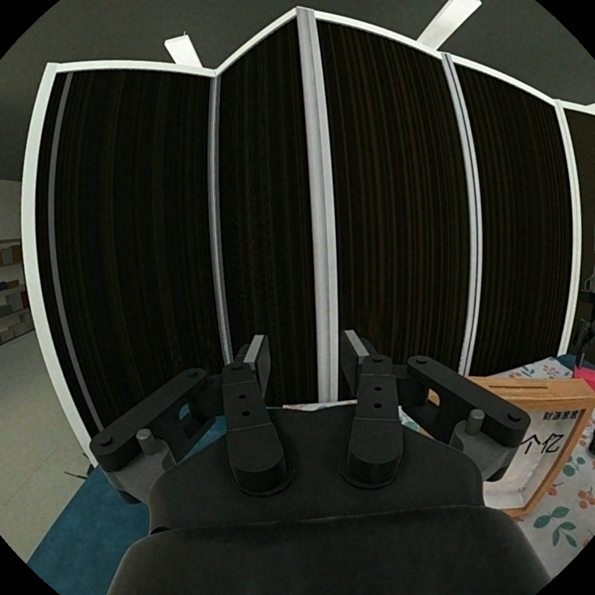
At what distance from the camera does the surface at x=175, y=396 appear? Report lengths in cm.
Around 8.2 centimetres.
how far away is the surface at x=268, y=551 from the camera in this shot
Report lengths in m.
Around 0.016 metres.
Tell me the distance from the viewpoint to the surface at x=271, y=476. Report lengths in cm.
Around 4.6 centimetres.
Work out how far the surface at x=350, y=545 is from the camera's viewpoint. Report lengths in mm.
Around 16 millimetres.
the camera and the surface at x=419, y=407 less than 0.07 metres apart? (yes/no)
No.
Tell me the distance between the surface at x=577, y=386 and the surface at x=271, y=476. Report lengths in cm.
Around 35.7 centimetres.
